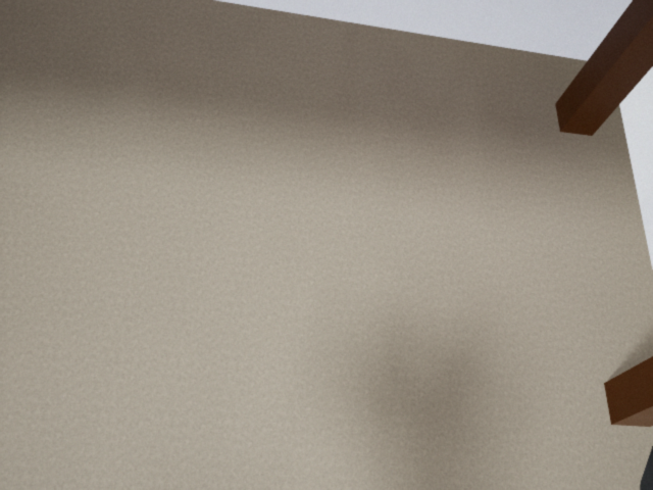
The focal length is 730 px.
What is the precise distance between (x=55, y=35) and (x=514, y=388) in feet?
2.404

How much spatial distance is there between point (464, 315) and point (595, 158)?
1.105 feet

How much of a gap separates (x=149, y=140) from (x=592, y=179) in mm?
603

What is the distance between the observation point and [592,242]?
38.16 inches

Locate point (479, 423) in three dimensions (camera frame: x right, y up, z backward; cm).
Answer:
(17.2, -20.1, -82.4)

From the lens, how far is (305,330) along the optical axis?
83.5cm

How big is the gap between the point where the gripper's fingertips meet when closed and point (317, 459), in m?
0.692

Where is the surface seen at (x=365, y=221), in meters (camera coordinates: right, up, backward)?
(0.049, 0.030, -0.917)

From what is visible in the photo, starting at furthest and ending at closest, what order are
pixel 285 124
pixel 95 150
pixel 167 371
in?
pixel 285 124, pixel 95 150, pixel 167 371

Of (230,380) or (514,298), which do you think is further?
(514,298)

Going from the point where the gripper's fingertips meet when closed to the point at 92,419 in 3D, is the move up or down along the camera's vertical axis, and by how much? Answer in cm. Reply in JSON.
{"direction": "down", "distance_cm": 14.8}

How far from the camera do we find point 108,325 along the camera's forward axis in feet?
2.606

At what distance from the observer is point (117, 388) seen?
2.512ft

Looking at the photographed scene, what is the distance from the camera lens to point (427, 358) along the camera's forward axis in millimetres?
848

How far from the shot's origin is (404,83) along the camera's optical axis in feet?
3.390

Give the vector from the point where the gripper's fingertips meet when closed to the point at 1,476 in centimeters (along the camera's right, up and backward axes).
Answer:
(-31.4, -19.4, -59.8)

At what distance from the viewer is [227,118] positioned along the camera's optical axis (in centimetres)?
94.7

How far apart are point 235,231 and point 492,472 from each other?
402 millimetres

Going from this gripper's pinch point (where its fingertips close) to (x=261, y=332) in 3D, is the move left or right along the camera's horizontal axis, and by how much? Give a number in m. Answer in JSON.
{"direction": "left", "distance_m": 0.072}

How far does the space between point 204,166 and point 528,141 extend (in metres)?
0.455

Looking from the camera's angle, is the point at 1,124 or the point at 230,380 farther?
the point at 1,124

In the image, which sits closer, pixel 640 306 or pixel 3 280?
pixel 3 280

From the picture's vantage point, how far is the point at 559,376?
870mm

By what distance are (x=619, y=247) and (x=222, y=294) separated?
531 mm

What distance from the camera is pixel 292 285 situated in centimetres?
85.8

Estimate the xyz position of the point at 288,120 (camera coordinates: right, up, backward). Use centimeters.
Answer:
(-5.1, 16.4, -96.5)

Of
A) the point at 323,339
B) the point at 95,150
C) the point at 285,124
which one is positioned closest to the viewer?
the point at 323,339
